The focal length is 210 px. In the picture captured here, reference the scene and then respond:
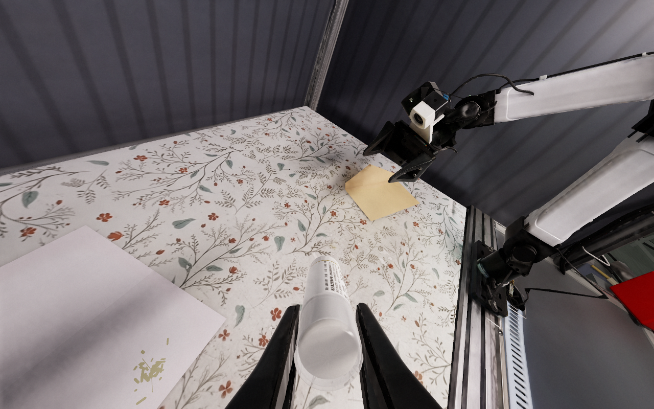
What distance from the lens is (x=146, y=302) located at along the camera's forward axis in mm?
265

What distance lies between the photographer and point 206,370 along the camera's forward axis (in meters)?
0.244

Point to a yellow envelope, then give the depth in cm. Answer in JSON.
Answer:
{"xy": [388, 201], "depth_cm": 58.9}

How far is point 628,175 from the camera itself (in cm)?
31.0

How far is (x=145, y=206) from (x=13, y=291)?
0.507 feet

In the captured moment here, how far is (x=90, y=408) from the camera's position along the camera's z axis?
0.650 ft

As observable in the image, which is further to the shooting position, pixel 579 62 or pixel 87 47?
pixel 579 62

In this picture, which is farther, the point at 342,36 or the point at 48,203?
the point at 342,36

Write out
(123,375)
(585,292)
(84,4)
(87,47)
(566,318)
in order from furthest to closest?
(585,292), (566,318), (87,47), (84,4), (123,375)

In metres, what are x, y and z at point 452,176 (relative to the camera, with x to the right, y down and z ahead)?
(0.438, -0.097, 0.741)

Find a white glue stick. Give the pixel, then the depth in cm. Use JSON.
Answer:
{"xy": [325, 271], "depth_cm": 13.0}

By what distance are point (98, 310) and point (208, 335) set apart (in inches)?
4.89

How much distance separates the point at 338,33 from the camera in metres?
0.727

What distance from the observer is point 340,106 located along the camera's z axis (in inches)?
33.21

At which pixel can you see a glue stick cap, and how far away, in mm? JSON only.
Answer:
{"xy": [330, 357], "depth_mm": 76}

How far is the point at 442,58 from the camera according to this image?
1.991ft

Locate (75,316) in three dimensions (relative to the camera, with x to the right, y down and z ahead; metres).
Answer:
(-0.277, 0.123, 0.235)

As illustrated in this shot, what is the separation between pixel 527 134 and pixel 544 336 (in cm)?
49.7

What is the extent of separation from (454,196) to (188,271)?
82.1 cm

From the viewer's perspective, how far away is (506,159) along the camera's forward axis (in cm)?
63.6
